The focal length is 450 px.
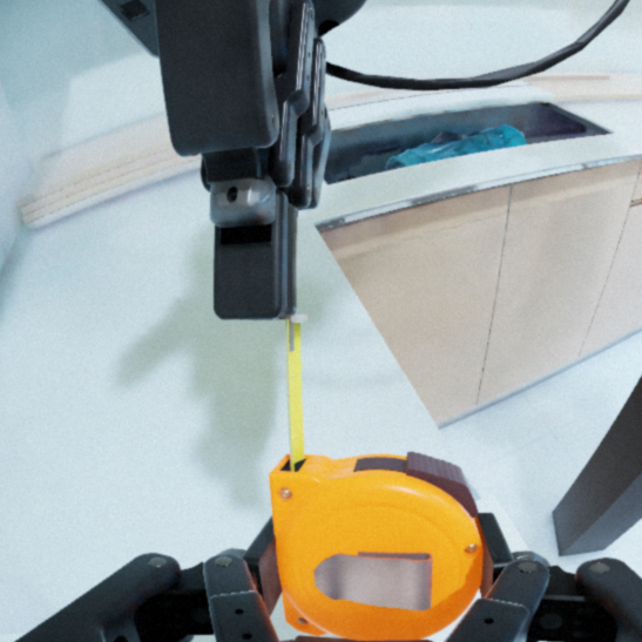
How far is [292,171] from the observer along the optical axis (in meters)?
0.127

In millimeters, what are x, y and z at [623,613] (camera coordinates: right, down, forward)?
(61, 63, 64)

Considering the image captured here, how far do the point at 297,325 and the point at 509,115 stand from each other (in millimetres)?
1267

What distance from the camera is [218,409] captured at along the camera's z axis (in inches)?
16.23

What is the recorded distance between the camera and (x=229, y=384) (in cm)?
43.2

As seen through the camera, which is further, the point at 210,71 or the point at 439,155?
the point at 439,155

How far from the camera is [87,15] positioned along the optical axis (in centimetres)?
74.4

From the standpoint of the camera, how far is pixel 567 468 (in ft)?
3.613

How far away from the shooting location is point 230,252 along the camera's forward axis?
13.0cm

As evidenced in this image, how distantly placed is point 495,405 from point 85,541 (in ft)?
4.073

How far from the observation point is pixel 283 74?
4.76 inches

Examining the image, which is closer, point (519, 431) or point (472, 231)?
point (472, 231)

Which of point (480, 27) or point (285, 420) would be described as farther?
point (480, 27)

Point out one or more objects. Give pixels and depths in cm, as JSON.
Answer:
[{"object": "cabinet door", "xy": [585, 221], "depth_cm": 86.4}, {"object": "beige board", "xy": [109, 159], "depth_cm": 78.1}, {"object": "orange tape measure", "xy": [369, 580], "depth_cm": 11.8}]

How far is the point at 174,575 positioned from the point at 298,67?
0.484 feet

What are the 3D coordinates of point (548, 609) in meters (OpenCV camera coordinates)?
(0.053, 0.072, 0.083)

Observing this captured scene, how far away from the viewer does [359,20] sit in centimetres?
93.3

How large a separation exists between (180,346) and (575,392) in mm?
1282
